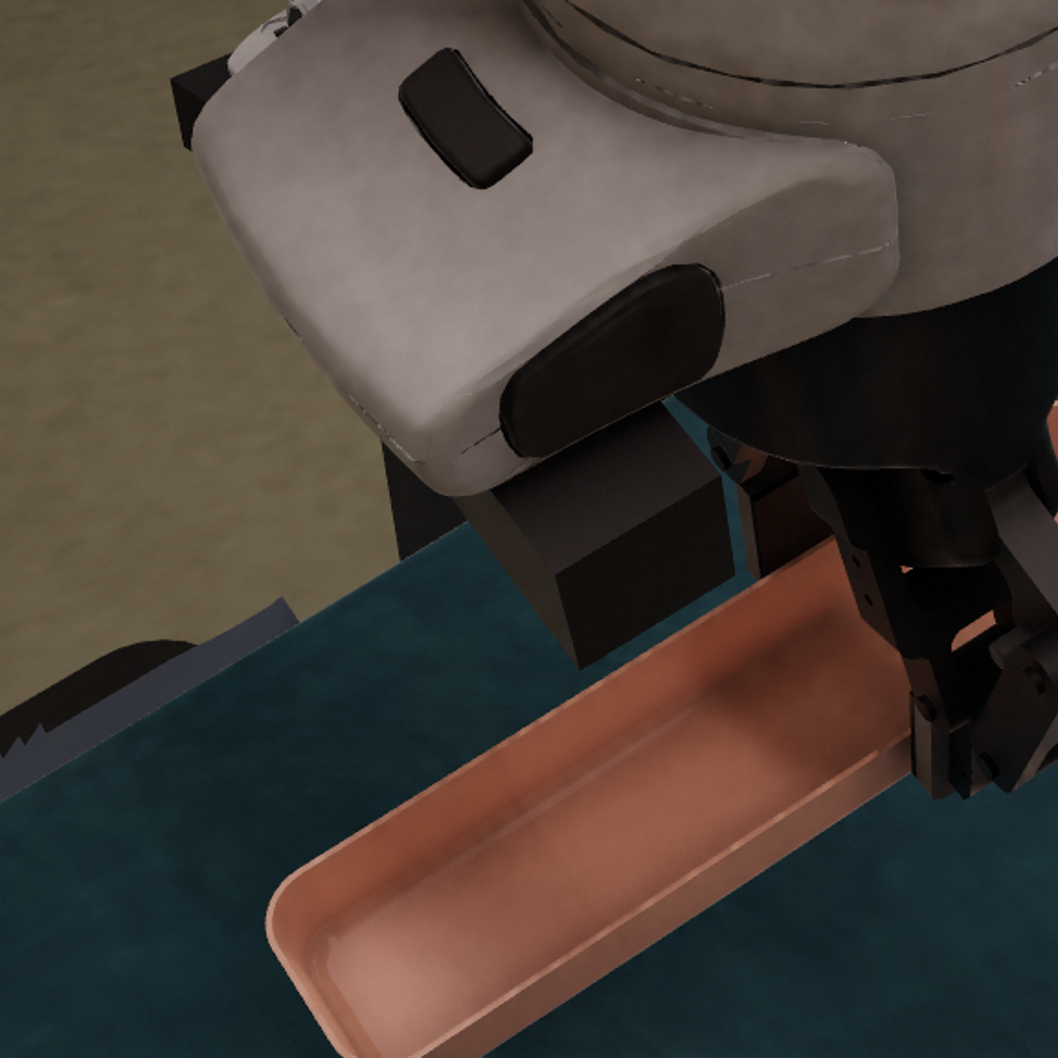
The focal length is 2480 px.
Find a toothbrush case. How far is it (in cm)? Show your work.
Pixel: (482, 934)
Edges: (538, 718), (671, 931)
Size in the image = sqrt((671 - 538)^2 + (931 - 718)^2) = 251 px
Real size ≈ 4.8 cm
Depth = focal length * real size / size in the image = 2480 * 4.8 / 251 = 47.4 cm
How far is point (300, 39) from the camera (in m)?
0.322
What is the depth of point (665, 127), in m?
0.300
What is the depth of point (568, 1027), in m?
0.562
